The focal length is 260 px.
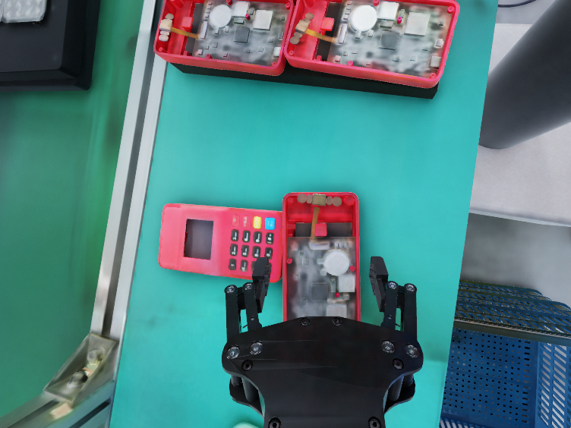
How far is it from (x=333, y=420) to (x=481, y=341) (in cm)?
101.0

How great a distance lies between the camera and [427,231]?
0.677 ft

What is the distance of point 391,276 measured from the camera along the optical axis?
217 millimetres

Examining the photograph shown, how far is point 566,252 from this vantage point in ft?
2.442

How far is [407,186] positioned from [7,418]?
14.70 inches

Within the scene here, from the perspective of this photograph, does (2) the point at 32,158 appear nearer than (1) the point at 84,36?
No

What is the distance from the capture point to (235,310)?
151 mm

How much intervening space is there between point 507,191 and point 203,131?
0.691m

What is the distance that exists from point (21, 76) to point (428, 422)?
525 mm

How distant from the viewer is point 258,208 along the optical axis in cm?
25.2

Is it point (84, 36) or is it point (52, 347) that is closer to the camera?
point (84, 36)

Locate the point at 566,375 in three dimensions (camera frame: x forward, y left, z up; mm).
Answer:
(656, -756, -428)

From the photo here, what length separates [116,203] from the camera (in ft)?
0.979

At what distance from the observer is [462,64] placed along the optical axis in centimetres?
19.3

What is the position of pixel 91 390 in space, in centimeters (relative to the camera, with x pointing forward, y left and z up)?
(28.2, 17.6, -16.1)

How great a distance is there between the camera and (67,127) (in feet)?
1.091

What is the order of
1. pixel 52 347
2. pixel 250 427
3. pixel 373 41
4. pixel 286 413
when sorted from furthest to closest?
pixel 52 347 > pixel 250 427 > pixel 373 41 > pixel 286 413
